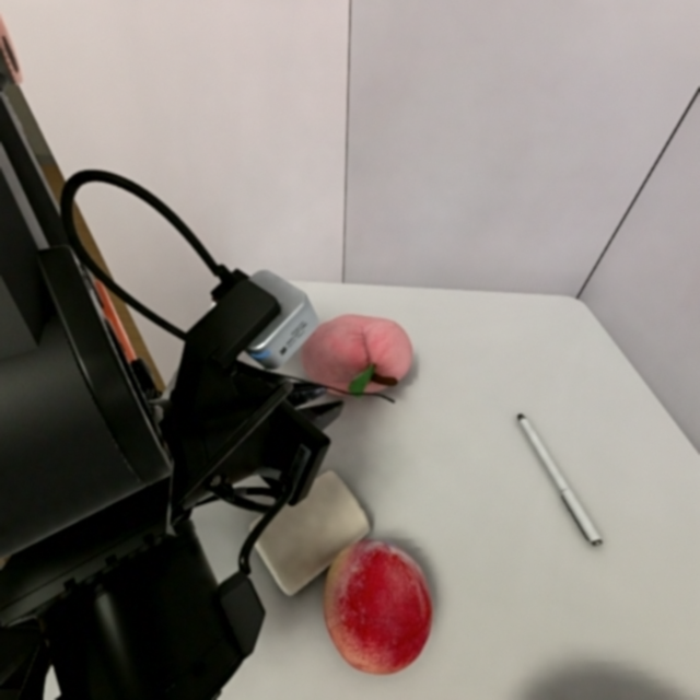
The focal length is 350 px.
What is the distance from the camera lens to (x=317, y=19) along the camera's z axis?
378mm

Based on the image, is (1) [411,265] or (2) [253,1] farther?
(1) [411,265]

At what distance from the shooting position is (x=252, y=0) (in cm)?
37.0

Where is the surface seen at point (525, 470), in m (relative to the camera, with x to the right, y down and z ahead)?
(0.179, 0.123, 0.361)

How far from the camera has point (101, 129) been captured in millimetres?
458

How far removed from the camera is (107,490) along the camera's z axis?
0.292 feet

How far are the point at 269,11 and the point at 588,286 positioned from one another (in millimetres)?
574

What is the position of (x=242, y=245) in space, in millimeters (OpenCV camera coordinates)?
(-171, -166, 561)

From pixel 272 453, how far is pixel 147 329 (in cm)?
60.0

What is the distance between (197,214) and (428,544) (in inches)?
20.63

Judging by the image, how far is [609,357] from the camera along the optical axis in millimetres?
492

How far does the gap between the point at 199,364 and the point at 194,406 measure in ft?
0.07

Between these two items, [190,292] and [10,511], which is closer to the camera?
[10,511]

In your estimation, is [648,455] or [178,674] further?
[648,455]

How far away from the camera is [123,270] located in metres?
0.60

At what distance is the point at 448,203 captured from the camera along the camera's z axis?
50.4 centimetres

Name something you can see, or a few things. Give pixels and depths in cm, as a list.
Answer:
- white pen [564,492]: 33.8 cm

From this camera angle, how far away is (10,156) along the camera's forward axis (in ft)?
0.58
